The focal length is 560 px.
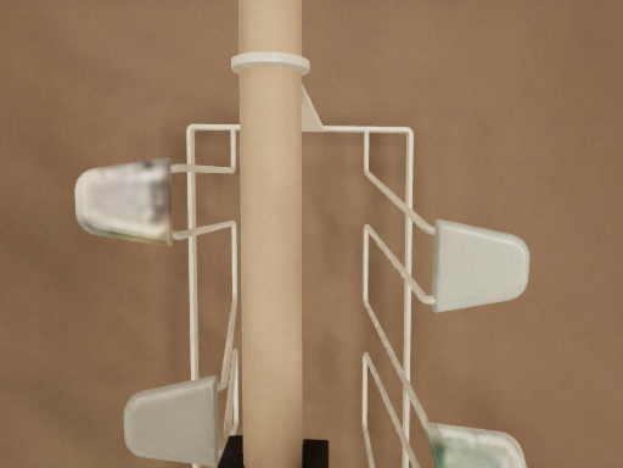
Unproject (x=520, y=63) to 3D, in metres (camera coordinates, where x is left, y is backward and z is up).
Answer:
(-0.128, -0.341, 0.104)

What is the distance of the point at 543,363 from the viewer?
0.358 metres

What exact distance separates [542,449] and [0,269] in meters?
0.367

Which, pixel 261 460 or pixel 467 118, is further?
pixel 467 118

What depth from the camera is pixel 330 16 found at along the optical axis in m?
0.340

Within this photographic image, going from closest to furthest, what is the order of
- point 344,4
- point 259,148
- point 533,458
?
1. point 259,148
2. point 344,4
3. point 533,458

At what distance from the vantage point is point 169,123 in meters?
0.346

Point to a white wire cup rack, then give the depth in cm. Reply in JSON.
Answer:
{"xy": [265, 310], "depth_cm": 12.7}

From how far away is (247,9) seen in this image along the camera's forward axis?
12.3 cm

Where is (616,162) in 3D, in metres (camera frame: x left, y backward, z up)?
(-0.189, -0.346, 0.044)

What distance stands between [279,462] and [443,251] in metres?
0.076

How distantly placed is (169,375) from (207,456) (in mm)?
196

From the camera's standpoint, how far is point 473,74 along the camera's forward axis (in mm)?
342

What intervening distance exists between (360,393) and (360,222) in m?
0.110

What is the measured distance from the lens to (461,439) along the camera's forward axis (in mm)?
178

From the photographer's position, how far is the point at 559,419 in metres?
0.361

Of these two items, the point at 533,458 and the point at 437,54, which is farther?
the point at 533,458

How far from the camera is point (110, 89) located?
0.344 m
